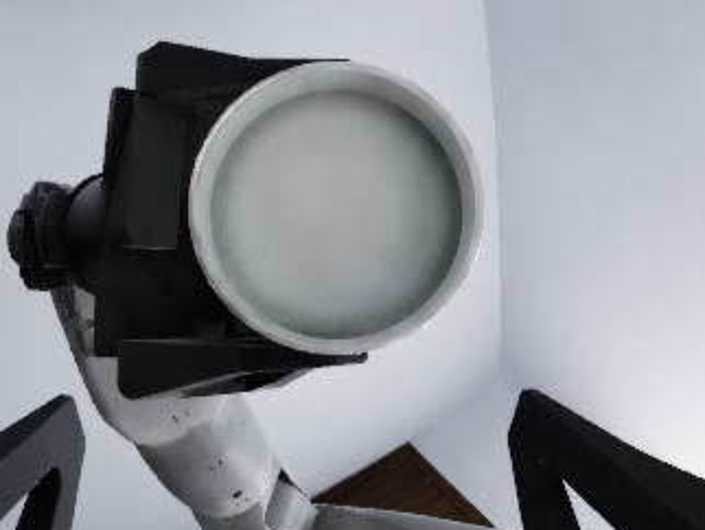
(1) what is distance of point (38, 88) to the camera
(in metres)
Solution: Approx. 1.549 metres.
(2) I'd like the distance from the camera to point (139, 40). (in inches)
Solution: Approx. 65.4 inches.
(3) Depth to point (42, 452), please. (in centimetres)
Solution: Approx. 8.8 centimetres.
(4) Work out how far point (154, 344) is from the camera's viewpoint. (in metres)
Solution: Approx. 0.171 metres.
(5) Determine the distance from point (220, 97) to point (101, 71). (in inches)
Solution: Approx. 67.4 inches.
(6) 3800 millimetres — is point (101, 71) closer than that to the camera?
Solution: Yes.
